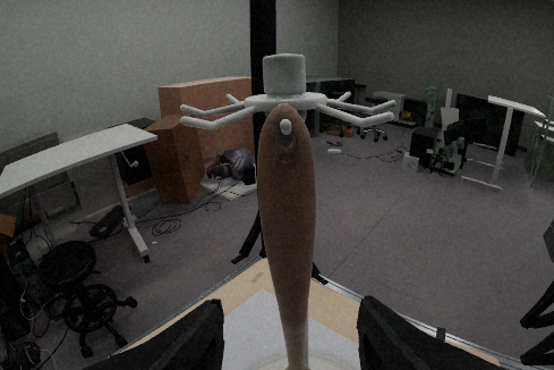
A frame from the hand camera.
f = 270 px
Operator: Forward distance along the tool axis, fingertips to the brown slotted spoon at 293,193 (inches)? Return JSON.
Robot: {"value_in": 1}
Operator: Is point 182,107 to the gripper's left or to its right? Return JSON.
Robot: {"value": "left"}
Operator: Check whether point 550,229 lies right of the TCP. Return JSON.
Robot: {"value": true}
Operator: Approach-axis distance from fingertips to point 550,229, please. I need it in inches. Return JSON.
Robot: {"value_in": 2}
